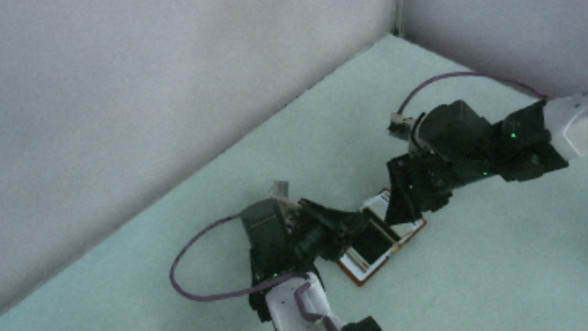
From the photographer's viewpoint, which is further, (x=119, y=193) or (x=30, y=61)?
(x=119, y=193)

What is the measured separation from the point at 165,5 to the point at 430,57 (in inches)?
25.89

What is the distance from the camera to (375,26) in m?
1.016

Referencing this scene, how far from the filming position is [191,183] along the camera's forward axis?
2.600ft

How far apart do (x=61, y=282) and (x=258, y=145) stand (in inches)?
16.47

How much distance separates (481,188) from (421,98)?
266mm

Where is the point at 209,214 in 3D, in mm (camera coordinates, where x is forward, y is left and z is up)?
(742, 156, -90)

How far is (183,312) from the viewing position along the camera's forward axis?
0.637 meters

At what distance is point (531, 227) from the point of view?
0.635m

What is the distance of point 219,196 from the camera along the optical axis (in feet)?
2.506

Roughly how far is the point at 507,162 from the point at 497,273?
0.800ft

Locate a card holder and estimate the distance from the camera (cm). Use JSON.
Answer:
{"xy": [347, 268], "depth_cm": 63.4}

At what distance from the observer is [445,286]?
599 millimetres

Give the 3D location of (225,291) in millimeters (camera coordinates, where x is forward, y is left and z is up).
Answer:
(648, 109, -204)

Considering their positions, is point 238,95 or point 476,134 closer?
point 476,134

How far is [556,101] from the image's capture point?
1.385 feet

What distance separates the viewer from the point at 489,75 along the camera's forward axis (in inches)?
20.29
